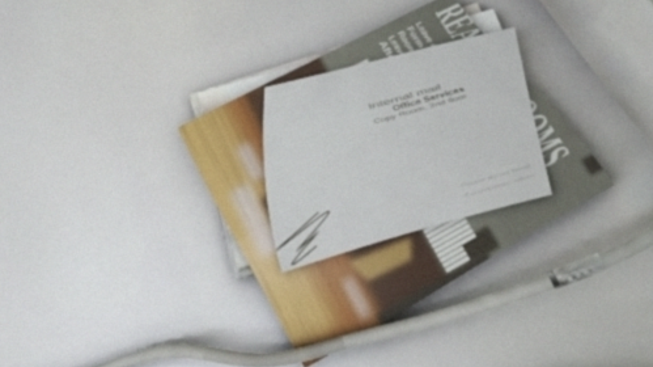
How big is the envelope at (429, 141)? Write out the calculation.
True size ≈ 21.8 cm
Edges: (265, 181), (533, 116)
Apparent size = √((533 - 265)² + (181 - 116)²) = 276 px
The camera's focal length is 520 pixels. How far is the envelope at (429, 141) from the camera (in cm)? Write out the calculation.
Distance = focal length × true size / apparent size = 520 × 21.8 / 276 = 41.1 cm
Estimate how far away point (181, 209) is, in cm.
43.4
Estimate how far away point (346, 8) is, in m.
0.481
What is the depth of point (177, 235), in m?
0.427
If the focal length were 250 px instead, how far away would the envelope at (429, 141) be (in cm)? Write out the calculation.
Distance = focal length × true size / apparent size = 250 × 21.8 / 276 = 19.7 cm
